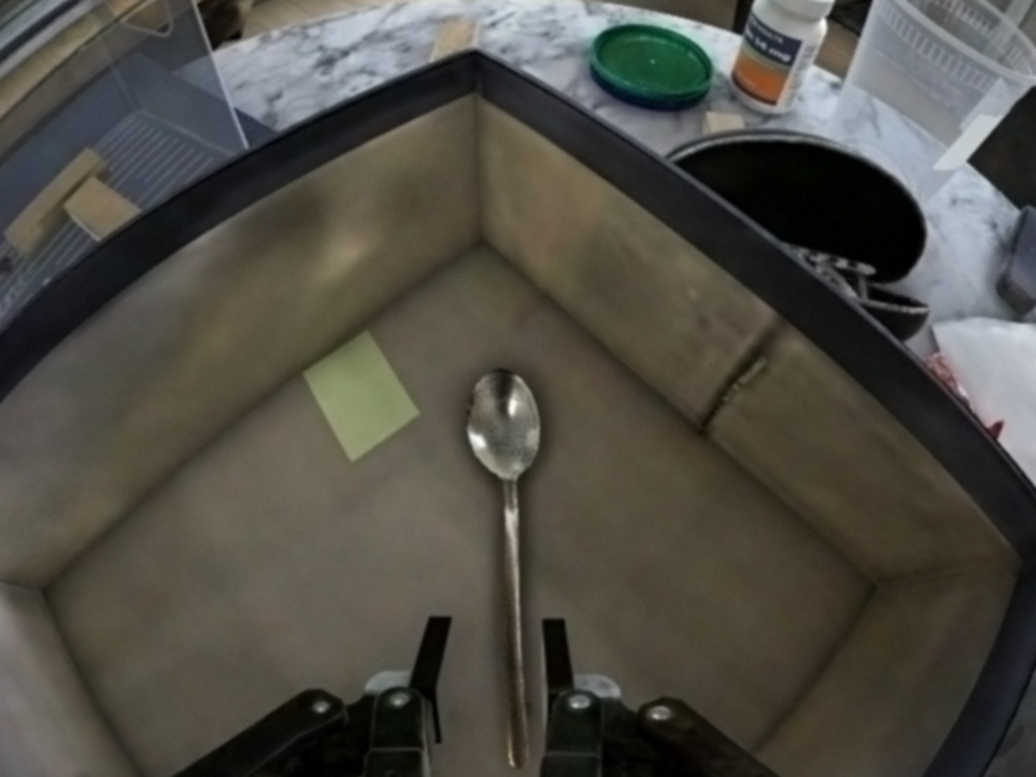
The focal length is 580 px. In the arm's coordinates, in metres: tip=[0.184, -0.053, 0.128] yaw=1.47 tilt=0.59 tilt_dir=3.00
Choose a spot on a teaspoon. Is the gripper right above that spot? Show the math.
Teaspoon: at (513, 407)
Where the gripper would land: (499, 638)
Gap right in the image ≈ 0.005 m
Gap up in the image ≈ 0.096 m
Image right, in the arm's axes = (cos(yaw), sin(yaw)) = (cos(1.47), sin(1.47)) = (0.101, 0.995)
Image up, in the arm's axes = (-sin(yaw), cos(yaw)) = (-0.995, 0.101)
Move = gap right × image right + gap up × image up = 0.005 × (0.101, 0.995) + 0.096 × (-0.995, 0.101) = (-0.095, 0.015) m
Goal = tip + move = (0.184, -0.053) + (-0.095, 0.015) = (0.089, -0.038) m
Length of the move = √((-0.095)² + 0.015²) = 0.096 m
Lined up (within 0.02 m)? 0.096 ≥ 0.02, so no
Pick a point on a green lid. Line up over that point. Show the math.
Green lid: at (654, 64)
Where the gripper would land: (499, 638)
Gap right in the image ≈ 0.102 m
Gap up in the image ≈ 0.348 m
Image right, in the arm's axes = (cos(yaw), sin(yaw)) = (cos(1.47), sin(1.47)) = (0.101, 0.995)
Image up, in the arm's axes = (-sin(yaw), cos(yaw)) = (-0.995, 0.101)
Move = gap right × image right + gap up × image up = 0.102 × (0.101, 0.995) + 0.348 × (-0.995, 0.101) = (-0.336, 0.137) m
Goal = tip + move = (0.184, -0.053) + (-0.336, 0.137) = (-0.152, 0.084) m
Length of the move = √((-0.336)² + 0.137²) = 0.363 m
Lined up to begin with (within 0.02 m)? 0.363 ≥ 0.02, so no
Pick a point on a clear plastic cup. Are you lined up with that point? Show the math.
Clear plastic cup: at (956, 77)
Where the gripper would land: (499, 638)
Gap right in the image ≈ 0.227 m
Gap up in the image ≈ 0.222 m
Image right, in the arm's axes = (cos(yaw), sin(yaw)) = (cos(1.47), sin(1.47)) = (0.101, 0.995)
Image up, in the arm's axes = (-sin(yaw), cos(yaw)) = (-0.995, 0.101)
Move = gap right × image right + gap up × image up = 0.227 × (0.101, 0.995) + 0.222 × (-0.995, 0.101) = (-0.198, 0.248) m
Goal = tip + move = (0.184, -0.053) + (-0.198, 0.248) = (-0.014, 0.195) m
Length of the move = √((-0.198)² + 0.248²) = 0.317 m
Lined up (within 0.02 m)? 0.317 ≥ 0.02, so no
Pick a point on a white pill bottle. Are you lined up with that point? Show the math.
White pill bottle: at (775, 29)
Where the gripper would land: (499, 638)
Gap right in the image ≈ 0.168 m
Gap up in the image ≈ 0.320 m
Image right, in the arm's axes = (cos(yaw), sin(yaw)) = (cos(1.47), sin(1.47)) = (0.101, 0.995)
Image up, in the arm's axes = (-sin(yaw), cos(yaw)) = (-0.995, 0.101)
Move = gap right × image right + gap up × image up = 0.168 × (0.101, 0.995) + 0.320 × (-0.995, 0.101) = (-0.301, 0.199) m
Goal = tip + move = (0.184, -0.053) + (-0.301, 0.199) = (-0.117, 0.146) m
Length of the move = √((-0.301)² + 0.199²) = 0.361 m
Lined up (within 0.02 m)? 0.361 ≥ 0.02, so no
